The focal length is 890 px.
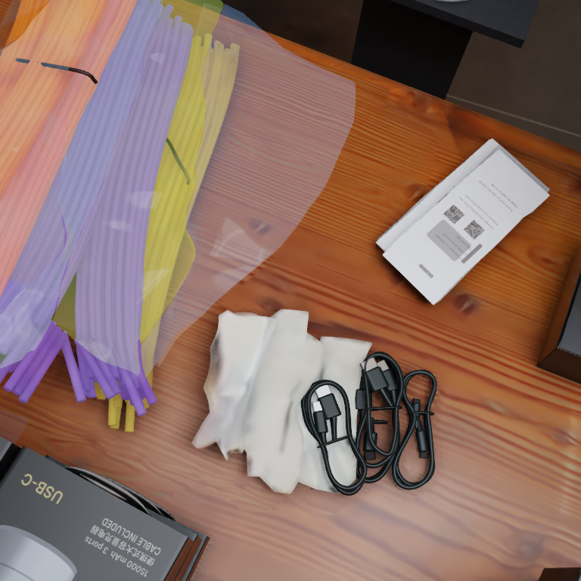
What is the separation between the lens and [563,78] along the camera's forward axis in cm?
159.7

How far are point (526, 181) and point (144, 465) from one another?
14.44 inches

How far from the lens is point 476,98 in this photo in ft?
5.170

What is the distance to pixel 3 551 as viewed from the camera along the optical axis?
0.452m

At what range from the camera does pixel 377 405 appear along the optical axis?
2.195 feet

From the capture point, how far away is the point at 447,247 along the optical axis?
68.6 cm

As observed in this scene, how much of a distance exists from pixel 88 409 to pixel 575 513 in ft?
1.195

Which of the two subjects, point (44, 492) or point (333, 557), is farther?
point (333, 557)

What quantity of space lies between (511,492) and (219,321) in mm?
247

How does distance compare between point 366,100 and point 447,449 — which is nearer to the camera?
point 447,449

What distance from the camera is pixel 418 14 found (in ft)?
2.906

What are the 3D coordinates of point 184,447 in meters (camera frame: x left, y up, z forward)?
(0.077, -0.115, 0.653)

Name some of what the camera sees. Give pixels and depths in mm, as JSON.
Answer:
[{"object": "tied cable", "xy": [422, 434], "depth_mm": 657}]

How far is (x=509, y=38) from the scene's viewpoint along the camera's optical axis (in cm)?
77.0

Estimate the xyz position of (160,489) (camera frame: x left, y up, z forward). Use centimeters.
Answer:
(9.4, -14.3, 64.3)

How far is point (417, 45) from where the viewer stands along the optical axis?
93.2 centimetres

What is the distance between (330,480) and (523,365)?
176 millimetres
